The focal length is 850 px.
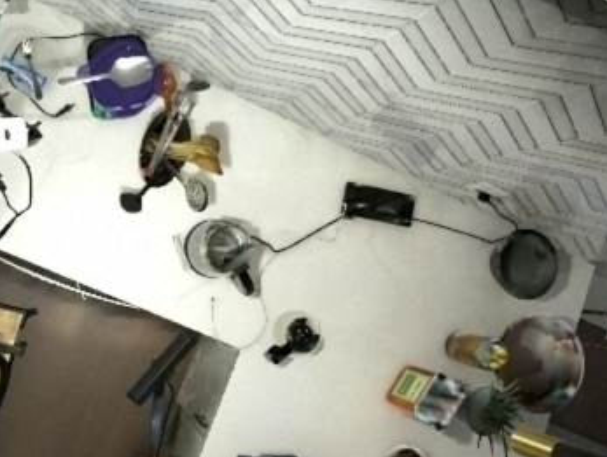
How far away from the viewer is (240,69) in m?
2.112

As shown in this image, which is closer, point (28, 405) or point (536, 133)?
point (536, 133)

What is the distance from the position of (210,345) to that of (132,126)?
0.901 m

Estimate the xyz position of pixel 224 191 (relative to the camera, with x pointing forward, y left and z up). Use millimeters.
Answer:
(2354, 217, 102)

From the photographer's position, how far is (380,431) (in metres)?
2.453

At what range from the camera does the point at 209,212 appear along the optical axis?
2341mm

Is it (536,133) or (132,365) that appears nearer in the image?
(536,133)

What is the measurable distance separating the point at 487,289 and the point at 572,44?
4.401 ft

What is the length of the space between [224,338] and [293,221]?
371 millimetres

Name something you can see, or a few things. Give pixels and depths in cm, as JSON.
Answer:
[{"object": "silver spatula", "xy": [126, 67], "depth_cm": 203.5}, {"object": "dark round cylinder", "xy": [529, 261], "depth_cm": 256.1}]

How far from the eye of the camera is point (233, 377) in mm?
2346

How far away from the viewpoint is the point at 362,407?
2.442 meters

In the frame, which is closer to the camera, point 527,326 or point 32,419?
point 527,326

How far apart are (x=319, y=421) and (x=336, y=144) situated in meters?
0.771

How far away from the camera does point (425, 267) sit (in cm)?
250.8

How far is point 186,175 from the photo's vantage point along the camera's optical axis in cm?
232.7

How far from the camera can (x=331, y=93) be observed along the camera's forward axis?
2016 mm

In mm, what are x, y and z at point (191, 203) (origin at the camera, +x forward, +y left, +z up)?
(2131, 280, 62)
